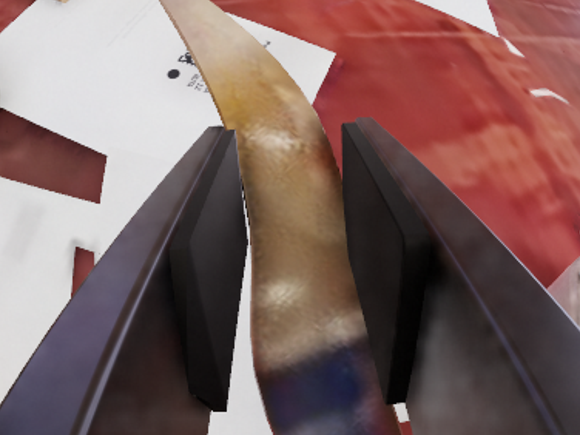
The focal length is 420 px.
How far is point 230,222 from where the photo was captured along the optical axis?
0.074 meters

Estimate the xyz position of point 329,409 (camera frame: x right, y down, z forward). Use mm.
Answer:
(8, 39, 78)

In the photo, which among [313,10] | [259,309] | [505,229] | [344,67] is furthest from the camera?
[313,10]

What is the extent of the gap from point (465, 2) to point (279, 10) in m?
0.205

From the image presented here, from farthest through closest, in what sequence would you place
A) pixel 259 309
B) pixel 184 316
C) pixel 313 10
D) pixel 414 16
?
1. pixel 414 16
2. pixel 313 10
3. pixel 259 309
4. pixel 184 316

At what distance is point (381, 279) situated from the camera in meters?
0.055

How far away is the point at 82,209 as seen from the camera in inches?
6.91

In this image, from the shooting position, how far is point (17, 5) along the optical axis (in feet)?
0.732

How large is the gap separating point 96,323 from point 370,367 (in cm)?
6.4

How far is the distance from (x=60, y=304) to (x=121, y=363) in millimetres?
155

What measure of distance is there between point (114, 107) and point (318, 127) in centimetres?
15.2

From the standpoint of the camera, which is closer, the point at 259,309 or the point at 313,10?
the point at 259,309

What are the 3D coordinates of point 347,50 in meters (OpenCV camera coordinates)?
(0.039, -0.115, 0.268)

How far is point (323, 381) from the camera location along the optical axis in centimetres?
8.1

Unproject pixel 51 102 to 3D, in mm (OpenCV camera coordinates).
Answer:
(-130, -62, 195)

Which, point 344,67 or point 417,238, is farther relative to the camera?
point 344,67

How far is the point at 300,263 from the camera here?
9.1cm

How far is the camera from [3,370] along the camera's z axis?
137 millimetres

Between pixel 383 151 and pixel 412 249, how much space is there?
27 millimetres

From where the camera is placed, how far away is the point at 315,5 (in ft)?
0.929

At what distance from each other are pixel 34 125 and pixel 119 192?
0.222 feet

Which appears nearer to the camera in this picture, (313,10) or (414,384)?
(414,384)

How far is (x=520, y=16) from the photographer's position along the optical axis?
0.377m
